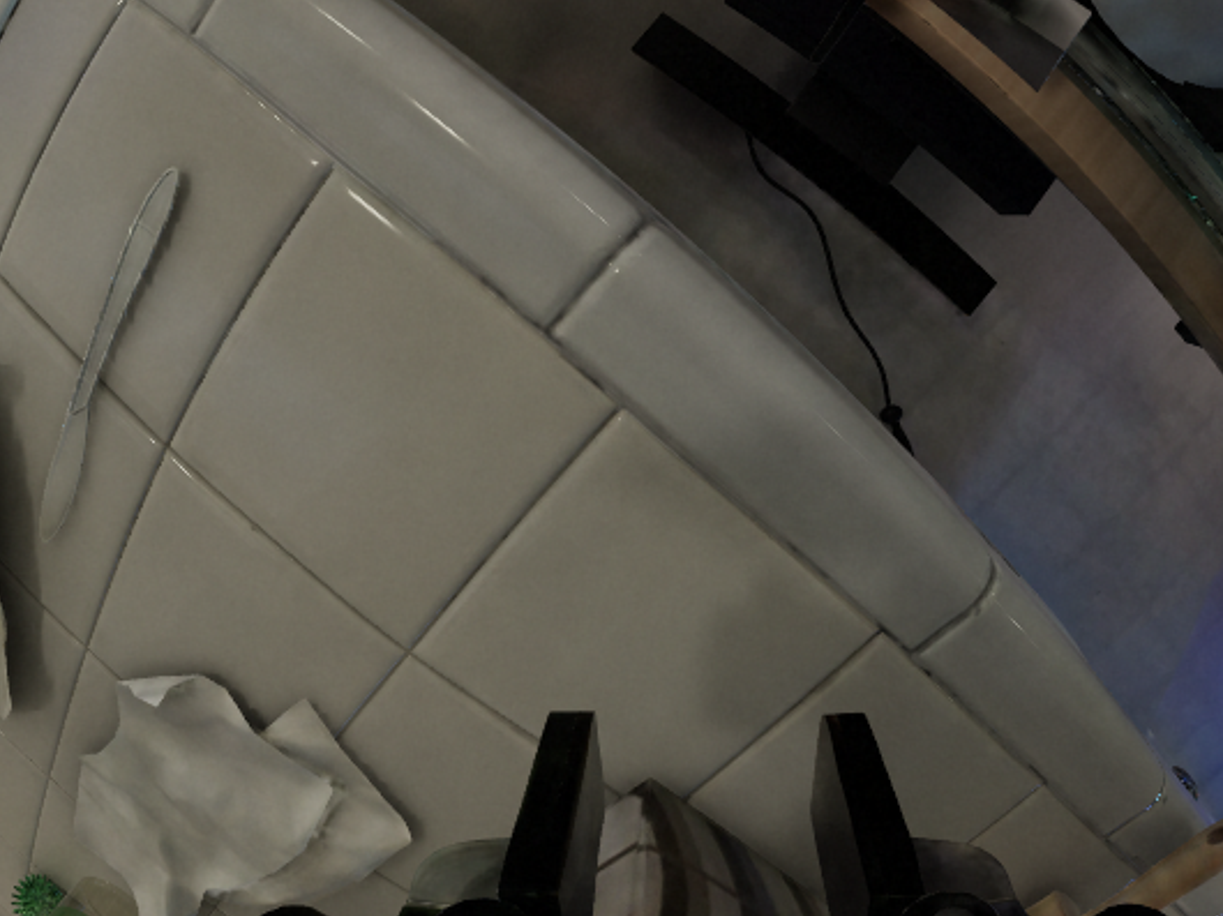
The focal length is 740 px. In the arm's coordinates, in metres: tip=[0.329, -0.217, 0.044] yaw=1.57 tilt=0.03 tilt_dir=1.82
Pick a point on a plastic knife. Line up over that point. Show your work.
Plastic knife: pixel (58, 504)
Spot straight below the gripper: (689, 505)
Error right in the image ≈ -0.238 m
Error up in the image ≈ 0.007 m
Image right, in the arm's axes = (cos(yaw), sin(yaw)) = (cos(1.57), sin(1.57)) = (0.001, 1.000)
Image up, in the arm's axes = (-sin(yaw), cos(yaw)) = (-1.000, 0.001)
Move = error right * image right + error up * image up = -0.238 * (0.001, 1.000) + 0.007 * (-1.000, 0.001) = (-0.007, -0.238) m
New position = tip + move = (0.329, -0.217) + (-0.007, -0.238) = (0.322, -0.455) m
Distance to move = sqrt((-0.007)^2 + (-0.238)^2) = 0.238 m
Lined up already (within 0.02 m)? 0.238 >= 0.02, so no
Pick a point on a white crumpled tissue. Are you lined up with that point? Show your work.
White crumpled tissue: pixel (197, 753)
Spot straight below the gripper: (689, 505)
Error right in the image ≈ -0.200 m
Error up in the image ≈ -0.099 m
Image right, in the arm's axes = (cos(yaw), sin(yaw)) = (cos(1.57), sin(1.57)) = (0.001, 1.000)
Image up, in the arm's axes = (-sin(yaw), cos(yaw)) = (-1.000, 0.001)
Move = error right * image right + error up * image up = -0.200 * (0.001, 1.000) + (-0.099) * (-1.000, 0.001) = (0.099, -0.200) m
New position = tip + move = (0.329, -0.217) + (0.099, -0.200) = (0.428, -0.417) m
Distance to move = sqrt(0.099^2 + (-0.200)^2) = 0.223 m
Lined up (within 0.02 m)? 0.223 >= 0.02, so no
